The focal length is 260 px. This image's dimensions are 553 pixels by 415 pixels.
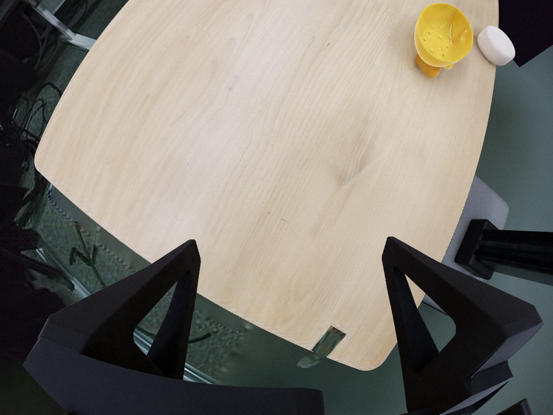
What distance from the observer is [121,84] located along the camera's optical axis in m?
0.29

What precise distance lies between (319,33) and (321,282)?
0.30 meters

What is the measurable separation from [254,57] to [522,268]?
707mm

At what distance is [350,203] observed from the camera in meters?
0.27

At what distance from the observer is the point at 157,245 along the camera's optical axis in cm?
27.7

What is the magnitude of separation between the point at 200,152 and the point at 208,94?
71 mm

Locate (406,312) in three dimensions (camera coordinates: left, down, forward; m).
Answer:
(-0.055, 0.044, 0.094)

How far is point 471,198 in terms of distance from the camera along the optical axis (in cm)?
69.7

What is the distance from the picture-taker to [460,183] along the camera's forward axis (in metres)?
0.27

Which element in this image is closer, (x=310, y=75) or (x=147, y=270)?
(x=147, y=270)

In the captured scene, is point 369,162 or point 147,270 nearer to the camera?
point 147,270

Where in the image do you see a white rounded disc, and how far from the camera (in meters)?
[494,42], 0.236 meters

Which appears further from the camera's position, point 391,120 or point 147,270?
point 391,120

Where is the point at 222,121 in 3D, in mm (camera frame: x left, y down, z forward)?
(61, -97, 279)

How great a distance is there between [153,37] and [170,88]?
107 mm

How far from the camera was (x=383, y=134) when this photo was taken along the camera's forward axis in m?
0.27

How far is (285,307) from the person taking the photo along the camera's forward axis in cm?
26.9

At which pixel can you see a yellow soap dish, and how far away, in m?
[442, 37], 0.253 m

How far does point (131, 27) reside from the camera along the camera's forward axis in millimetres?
291
